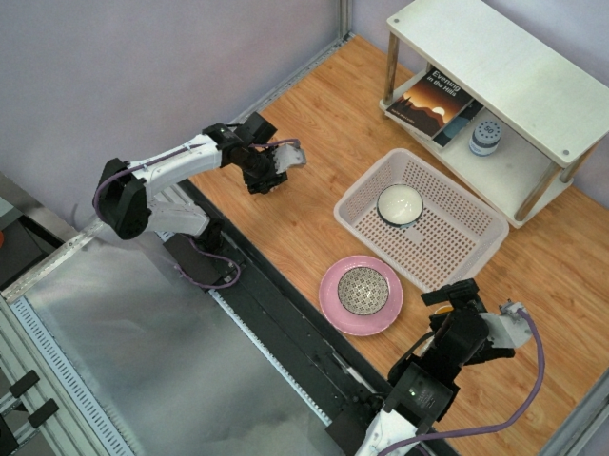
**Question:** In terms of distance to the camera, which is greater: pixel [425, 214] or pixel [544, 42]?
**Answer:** Pixel [425, 214]

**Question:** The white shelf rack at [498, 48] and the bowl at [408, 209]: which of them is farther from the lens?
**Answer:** The bowl

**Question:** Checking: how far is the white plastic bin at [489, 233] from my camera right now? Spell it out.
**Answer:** One hundred eighteen centimetres

